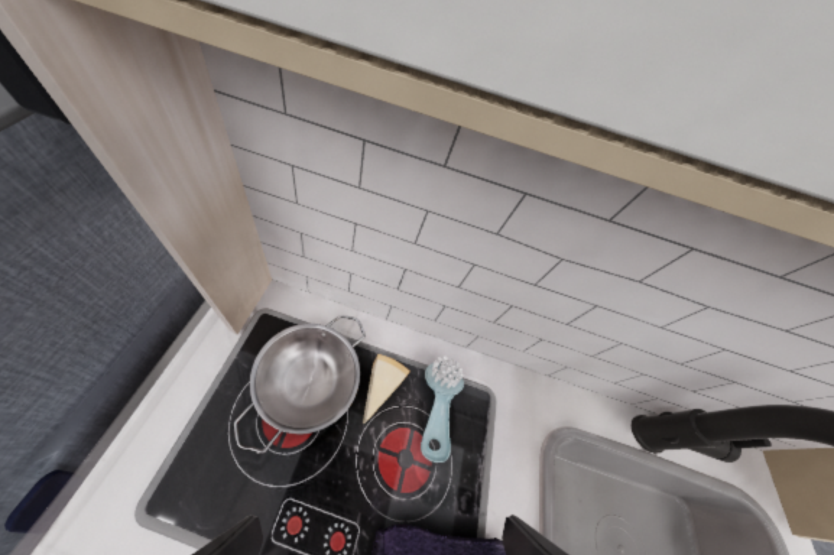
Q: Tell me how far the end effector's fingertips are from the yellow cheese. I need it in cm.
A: About 19.1 cm.
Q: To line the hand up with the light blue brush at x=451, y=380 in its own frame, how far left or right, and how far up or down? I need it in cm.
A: Right by 6.4 cm; down by 10.2 cm.
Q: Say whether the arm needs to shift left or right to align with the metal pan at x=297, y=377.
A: Left.
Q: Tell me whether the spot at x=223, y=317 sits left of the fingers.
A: Yes.
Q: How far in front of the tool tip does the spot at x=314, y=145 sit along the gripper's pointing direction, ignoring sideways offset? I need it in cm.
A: About 14.8 cm.
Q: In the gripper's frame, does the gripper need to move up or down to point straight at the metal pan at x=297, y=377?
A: Down.
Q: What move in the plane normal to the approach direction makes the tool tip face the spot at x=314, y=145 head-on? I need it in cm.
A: Left by 4.5 cm; up by 11.2 cm.
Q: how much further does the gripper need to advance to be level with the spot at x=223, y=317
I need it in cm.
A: About 19.5 cm.
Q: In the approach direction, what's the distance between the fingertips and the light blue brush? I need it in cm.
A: About 18.4 cm.
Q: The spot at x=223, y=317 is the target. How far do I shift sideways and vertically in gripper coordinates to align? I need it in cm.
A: Left by 15.4 cm; down by 3.8 cm.
